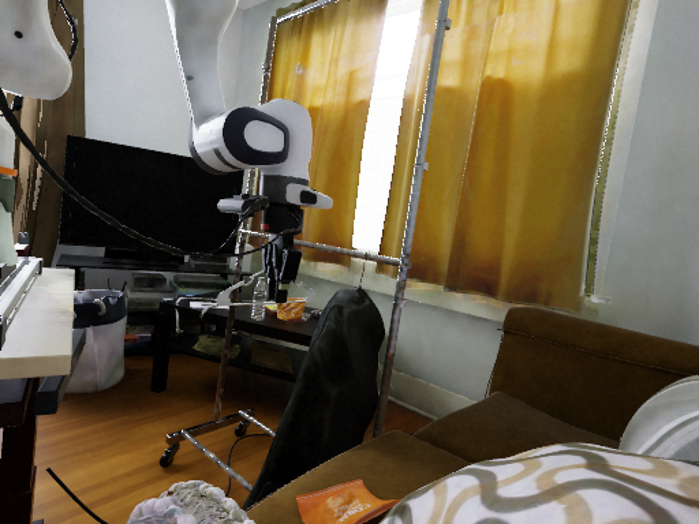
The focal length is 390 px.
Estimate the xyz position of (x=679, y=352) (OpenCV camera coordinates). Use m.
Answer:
(0.938, 0.258, 1.099)

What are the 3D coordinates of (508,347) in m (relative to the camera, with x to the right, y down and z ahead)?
(0.568, 0.305, 1.381)

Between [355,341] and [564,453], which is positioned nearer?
[564,453]

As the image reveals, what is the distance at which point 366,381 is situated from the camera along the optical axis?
100.7 centimetres

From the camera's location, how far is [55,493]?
1.171 m

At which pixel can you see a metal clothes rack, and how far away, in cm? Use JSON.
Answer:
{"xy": [417, 175], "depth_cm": 97.6}

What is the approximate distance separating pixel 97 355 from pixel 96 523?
893 mm

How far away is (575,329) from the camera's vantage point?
1267mm

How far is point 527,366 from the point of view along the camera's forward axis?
1.319 meters

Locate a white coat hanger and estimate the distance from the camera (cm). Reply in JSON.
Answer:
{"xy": [220, 299], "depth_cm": 118.3}

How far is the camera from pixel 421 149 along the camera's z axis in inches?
38.24

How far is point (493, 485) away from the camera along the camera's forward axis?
444mm

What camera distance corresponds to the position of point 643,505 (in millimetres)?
322

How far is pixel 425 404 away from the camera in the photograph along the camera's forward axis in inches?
79.78

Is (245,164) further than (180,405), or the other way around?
(180,405)

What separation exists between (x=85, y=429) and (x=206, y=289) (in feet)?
3.581

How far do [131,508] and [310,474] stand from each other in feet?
2.641

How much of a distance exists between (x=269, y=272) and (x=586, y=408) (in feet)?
3.565

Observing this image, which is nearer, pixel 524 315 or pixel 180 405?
pixel 524 315
